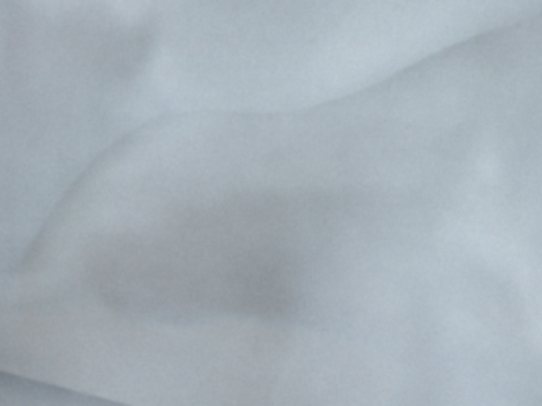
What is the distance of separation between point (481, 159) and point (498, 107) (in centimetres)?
1.1

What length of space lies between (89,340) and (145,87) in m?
0.05

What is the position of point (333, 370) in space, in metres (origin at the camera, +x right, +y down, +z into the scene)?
(0.013, 0.035, 0.160)

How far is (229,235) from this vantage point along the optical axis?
155mm

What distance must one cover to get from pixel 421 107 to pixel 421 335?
0.157 ft

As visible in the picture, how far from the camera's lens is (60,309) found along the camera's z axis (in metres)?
0.16

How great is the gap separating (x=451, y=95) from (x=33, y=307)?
96 mm

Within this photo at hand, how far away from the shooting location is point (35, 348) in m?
0.16

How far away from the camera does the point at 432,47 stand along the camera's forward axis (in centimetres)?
14.7

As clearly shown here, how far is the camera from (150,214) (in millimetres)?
154

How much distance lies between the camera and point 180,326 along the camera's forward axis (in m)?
0.16

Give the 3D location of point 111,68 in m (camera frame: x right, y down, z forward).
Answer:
(-0.031, -0.026, 0.146)

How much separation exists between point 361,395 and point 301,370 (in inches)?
0.55

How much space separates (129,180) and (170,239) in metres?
0.01

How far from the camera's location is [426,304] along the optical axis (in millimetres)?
158

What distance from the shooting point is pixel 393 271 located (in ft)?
0.51

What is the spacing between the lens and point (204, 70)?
14.7 centimetres

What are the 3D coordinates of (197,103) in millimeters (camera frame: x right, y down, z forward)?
(-14, -20, 150)
